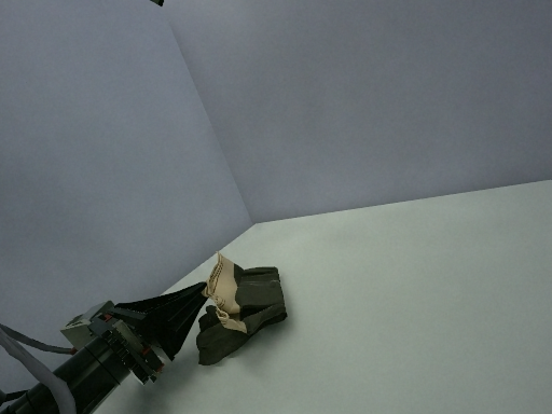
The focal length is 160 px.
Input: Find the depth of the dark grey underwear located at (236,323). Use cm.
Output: Approximately 18.0 cm.
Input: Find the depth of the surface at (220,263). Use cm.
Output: Approximately 28.2 cm.
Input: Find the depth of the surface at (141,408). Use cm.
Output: Approximately 19.1 cm.
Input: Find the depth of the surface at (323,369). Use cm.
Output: Approximately 16.1 cm.
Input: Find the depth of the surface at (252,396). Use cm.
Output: Approximately 16.2 cm.
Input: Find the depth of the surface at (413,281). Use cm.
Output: Approximately 21.0 cm.
